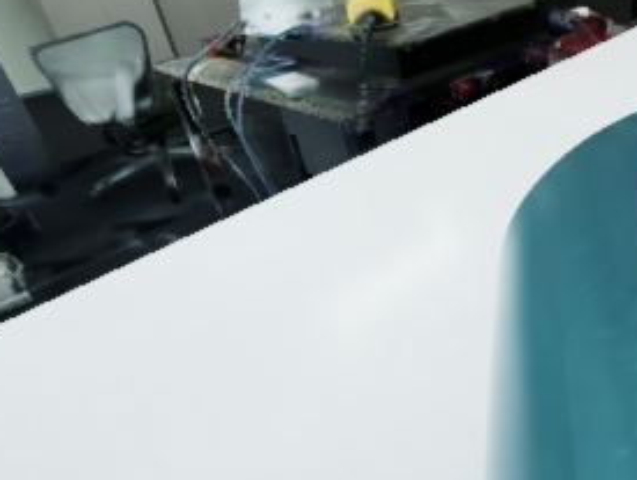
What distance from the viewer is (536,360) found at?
0.07m

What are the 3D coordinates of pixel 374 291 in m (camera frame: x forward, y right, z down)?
(0.290, 0.037, 0.029)

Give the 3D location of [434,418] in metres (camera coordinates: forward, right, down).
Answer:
(0.207, 0.051, 0.075)

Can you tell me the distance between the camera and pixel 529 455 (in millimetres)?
57

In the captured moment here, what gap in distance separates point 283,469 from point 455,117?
39.2cm

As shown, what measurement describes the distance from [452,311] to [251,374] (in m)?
0.10

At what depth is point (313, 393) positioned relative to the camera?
9.47 inches

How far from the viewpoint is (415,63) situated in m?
0.90

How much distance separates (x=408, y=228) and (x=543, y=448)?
0.29 meters

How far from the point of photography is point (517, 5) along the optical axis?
0.96m

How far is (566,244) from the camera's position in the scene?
7.3cm

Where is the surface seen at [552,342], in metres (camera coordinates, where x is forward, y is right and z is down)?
(0.063, 0.032, 0.014)

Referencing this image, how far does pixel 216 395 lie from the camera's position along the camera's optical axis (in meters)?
0.26

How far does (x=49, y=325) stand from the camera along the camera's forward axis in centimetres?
34.9

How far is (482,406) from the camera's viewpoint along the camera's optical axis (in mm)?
204

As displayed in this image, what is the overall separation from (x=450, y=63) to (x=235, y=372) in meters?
0.86
